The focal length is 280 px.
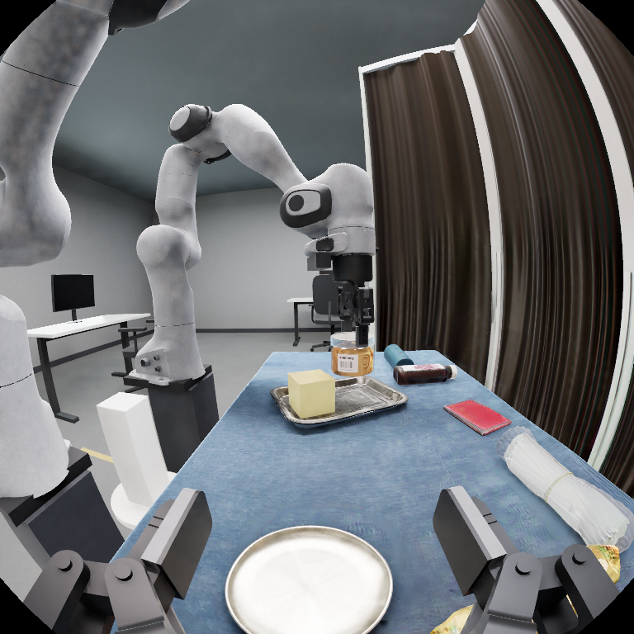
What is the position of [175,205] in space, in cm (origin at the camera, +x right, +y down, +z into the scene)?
(-35.3, -27.7, 60.8)

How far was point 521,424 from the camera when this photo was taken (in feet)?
1.270

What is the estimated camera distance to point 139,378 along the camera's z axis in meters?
0.626

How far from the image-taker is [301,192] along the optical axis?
0.476m

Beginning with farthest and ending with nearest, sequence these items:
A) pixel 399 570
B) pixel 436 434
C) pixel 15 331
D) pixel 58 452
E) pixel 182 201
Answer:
pixel 182 201 > pixel 436 434 > pixel 58 452 > pixel 15 331 > pixel 399 570

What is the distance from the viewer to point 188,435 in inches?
25.40

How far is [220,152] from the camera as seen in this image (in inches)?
25.21

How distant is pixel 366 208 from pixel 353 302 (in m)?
0.171

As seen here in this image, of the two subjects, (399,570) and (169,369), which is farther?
(169,369)

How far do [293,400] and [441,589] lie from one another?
41.8 cm

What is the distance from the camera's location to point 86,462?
27.4cm

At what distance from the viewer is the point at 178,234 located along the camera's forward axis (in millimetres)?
598

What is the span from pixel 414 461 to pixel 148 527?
366mm

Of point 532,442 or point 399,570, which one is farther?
point 532,442

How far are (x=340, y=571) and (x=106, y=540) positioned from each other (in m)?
0.373

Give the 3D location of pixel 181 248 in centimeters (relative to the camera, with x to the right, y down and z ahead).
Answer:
(-32.1, -16.1, 60.2)

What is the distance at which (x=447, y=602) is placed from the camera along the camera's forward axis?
0.411ft
